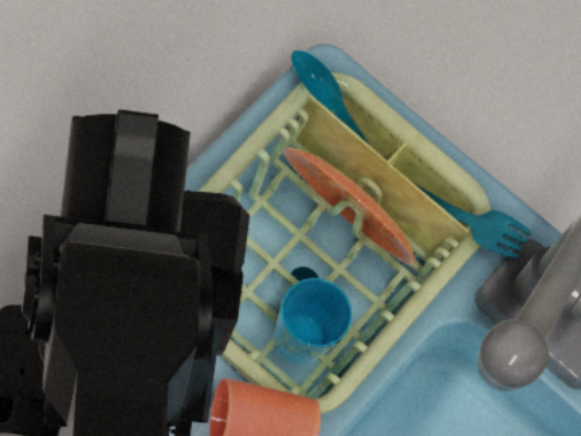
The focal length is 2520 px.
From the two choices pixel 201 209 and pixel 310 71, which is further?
pixel 310 71

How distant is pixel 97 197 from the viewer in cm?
116.1

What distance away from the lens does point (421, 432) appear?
147.2cm

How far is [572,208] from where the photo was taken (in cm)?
158.2

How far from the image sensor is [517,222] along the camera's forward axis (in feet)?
4.717

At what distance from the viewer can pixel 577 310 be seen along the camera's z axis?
1.404m

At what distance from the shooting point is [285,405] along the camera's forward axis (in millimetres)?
1362

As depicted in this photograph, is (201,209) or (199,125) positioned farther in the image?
(199,125)

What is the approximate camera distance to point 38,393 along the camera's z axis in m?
1.239

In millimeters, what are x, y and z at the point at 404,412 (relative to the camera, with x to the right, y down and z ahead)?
(67, 114, 1474)

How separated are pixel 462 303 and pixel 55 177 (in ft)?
0.872

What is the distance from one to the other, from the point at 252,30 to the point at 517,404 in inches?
11.62

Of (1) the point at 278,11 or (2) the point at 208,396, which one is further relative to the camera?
(1) the point at 278,11

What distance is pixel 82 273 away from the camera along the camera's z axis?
42.57 inches

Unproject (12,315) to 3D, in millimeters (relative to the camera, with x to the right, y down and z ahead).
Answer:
(-139, 49, 1260)

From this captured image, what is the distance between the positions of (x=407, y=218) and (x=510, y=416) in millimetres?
132

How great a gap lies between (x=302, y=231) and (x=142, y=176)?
350 millimetres
